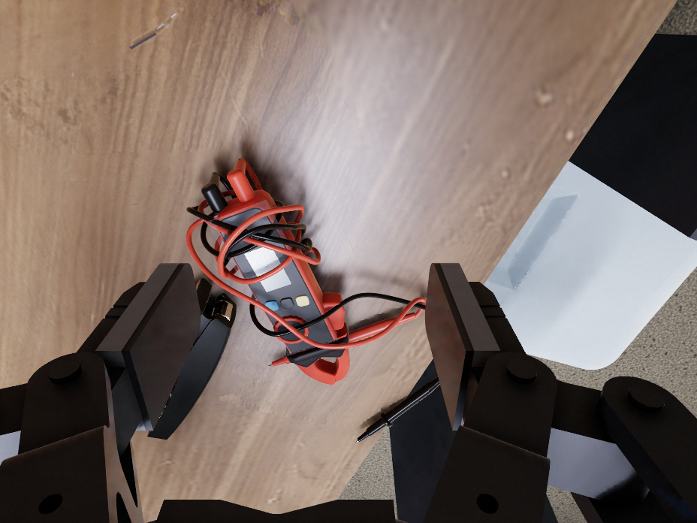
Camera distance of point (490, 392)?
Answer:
3.0 in
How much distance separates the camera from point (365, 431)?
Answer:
16.3 in
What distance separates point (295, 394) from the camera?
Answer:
16.0 in
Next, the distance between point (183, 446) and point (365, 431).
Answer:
7.1 in
